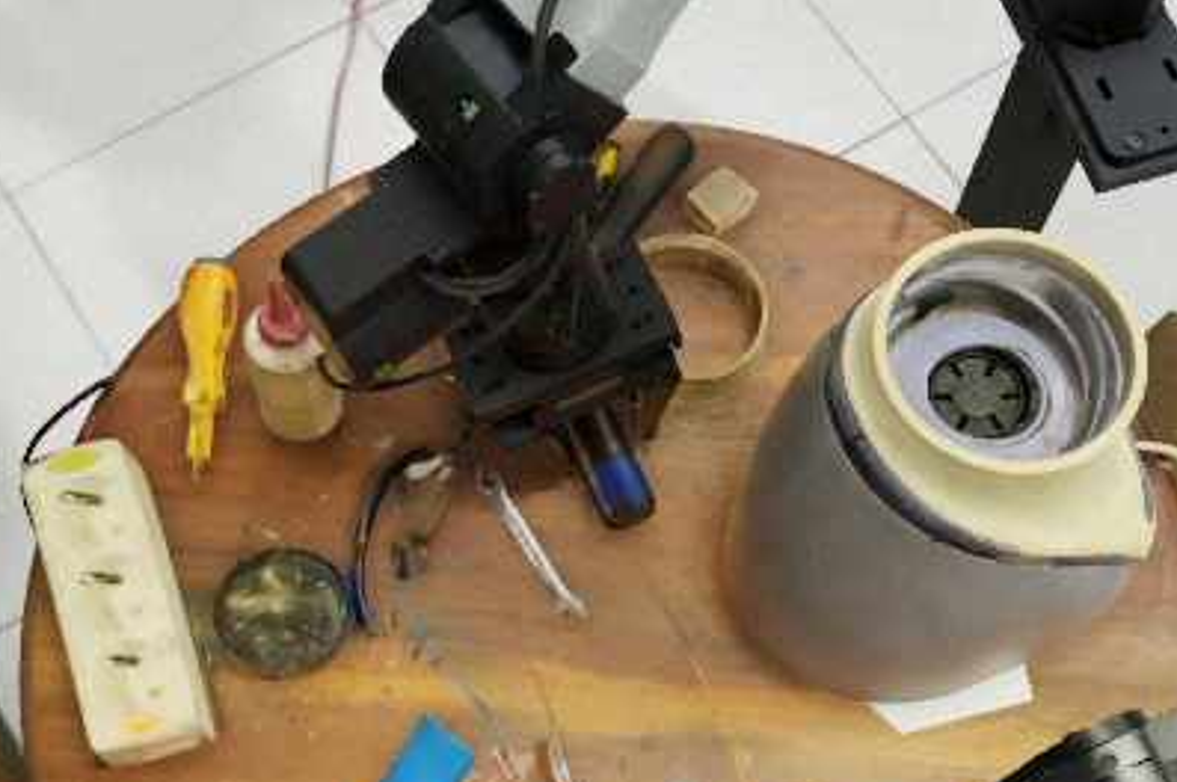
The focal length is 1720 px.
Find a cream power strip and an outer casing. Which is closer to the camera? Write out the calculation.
Cream power strip: pixel (146, 626), depth: about 82.0 cm
Outer casing: pixel (1068, 487), depth: about 69.0 cm
Compare the depths: 69.0 < 82.0
Answer: outer casing
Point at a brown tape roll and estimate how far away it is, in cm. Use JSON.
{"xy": [715, 265], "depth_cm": 91.7}
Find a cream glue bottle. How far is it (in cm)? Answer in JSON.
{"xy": [280, 383], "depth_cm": 83.1}
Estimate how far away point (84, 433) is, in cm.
88.6
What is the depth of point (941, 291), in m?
0.728
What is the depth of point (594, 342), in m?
0.781
